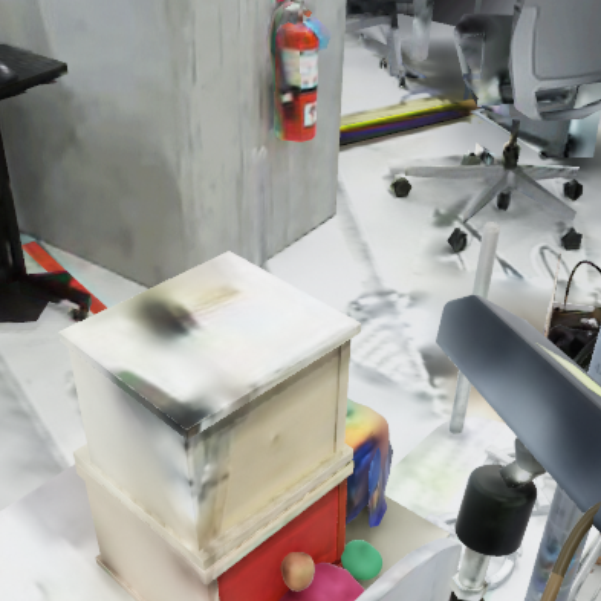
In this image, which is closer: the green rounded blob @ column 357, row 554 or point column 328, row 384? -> point column 328, row 384
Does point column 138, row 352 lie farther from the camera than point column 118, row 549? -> no
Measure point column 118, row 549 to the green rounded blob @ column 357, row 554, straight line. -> roughly 6.5 inches
